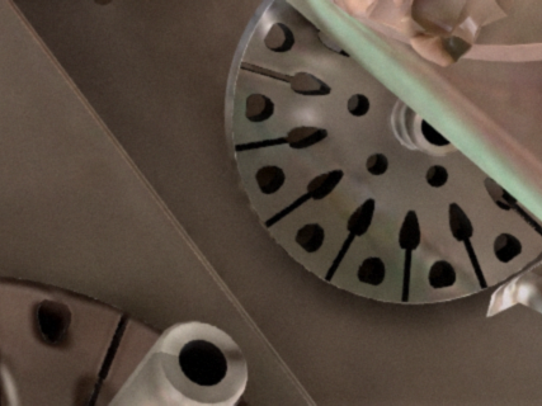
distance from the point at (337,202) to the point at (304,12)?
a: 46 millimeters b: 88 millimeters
b
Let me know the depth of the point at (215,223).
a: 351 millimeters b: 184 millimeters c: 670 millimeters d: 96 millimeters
c
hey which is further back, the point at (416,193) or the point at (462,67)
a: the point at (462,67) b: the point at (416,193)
b
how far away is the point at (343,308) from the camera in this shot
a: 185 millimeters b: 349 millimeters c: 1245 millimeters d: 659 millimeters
d
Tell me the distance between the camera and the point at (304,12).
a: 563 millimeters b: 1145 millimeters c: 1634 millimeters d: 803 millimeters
a
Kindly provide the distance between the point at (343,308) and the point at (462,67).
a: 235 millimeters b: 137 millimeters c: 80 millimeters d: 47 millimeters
b
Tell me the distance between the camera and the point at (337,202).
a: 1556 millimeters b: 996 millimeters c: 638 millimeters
c
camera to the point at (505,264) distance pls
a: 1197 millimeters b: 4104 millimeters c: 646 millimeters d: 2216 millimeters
c
